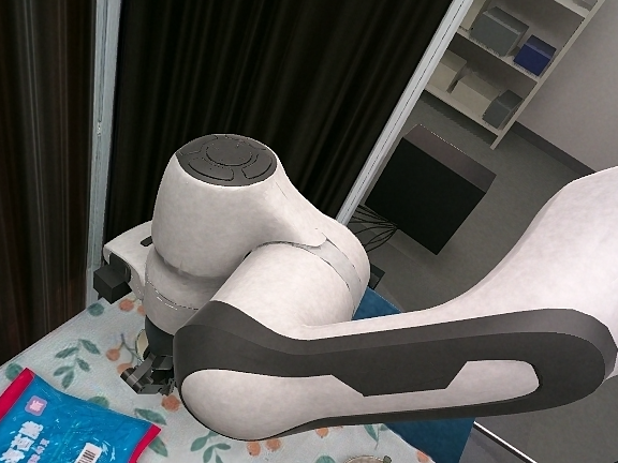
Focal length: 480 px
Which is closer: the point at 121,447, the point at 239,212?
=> point at 239,212
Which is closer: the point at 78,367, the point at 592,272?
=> point at 592,272
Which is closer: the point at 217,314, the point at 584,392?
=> point at 584,392
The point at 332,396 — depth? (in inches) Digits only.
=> 10.4
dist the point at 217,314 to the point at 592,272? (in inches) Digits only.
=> 8.1
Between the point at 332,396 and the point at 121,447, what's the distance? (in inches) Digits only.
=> 17.6
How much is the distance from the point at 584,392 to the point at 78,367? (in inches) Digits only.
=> 25.0
